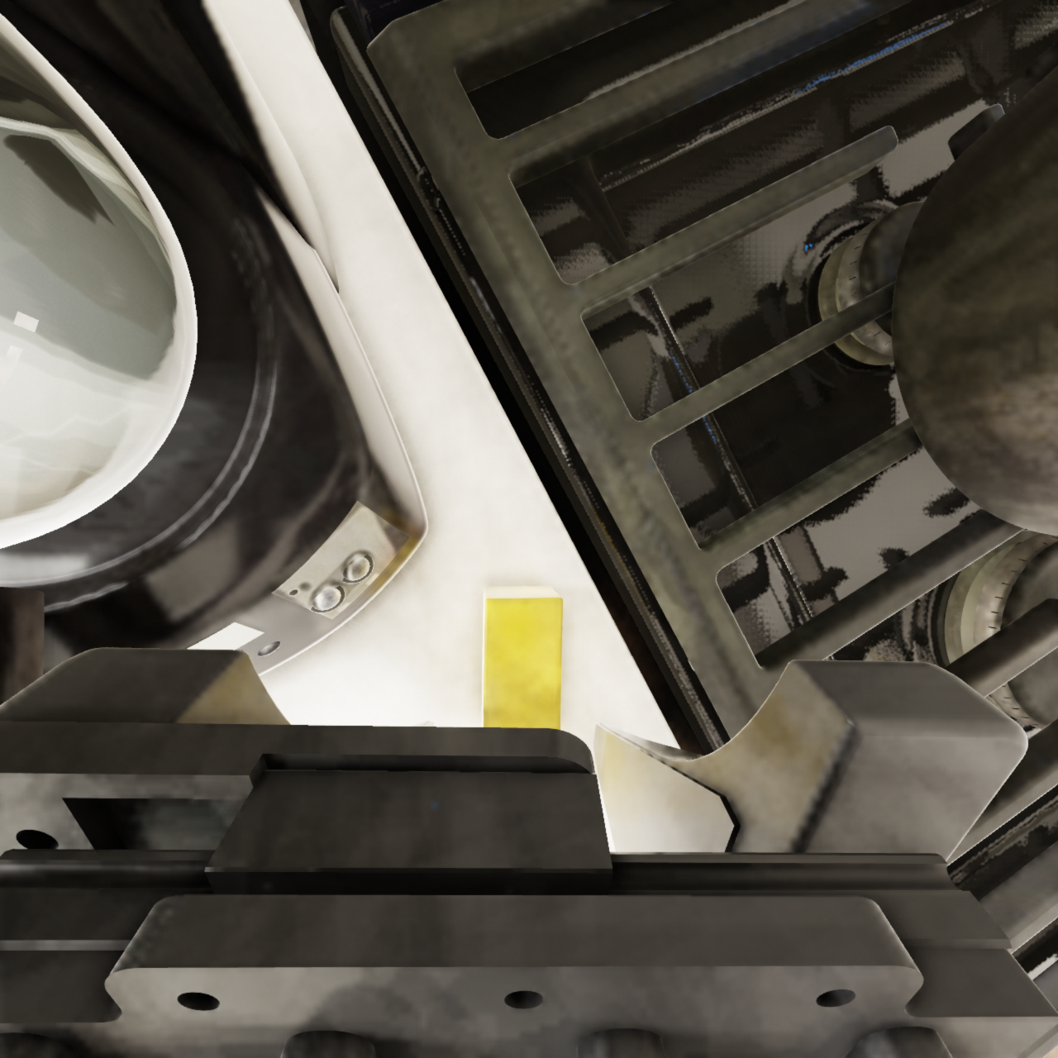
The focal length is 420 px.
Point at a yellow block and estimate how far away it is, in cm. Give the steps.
Location: (507, 675)
Opposite edges: (482, 656), (561, 658)
Size in pixels = √((561 − 482)² + (658 − 656)²) = 79 px
Physical size ≈ 2.8 cm
Distance = focal length × physical size / size in pixels = 420 × 2.8 / 79 = 14.9 cm
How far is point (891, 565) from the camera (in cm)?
23.2
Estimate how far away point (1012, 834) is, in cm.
24.8
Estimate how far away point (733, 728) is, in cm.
15.9
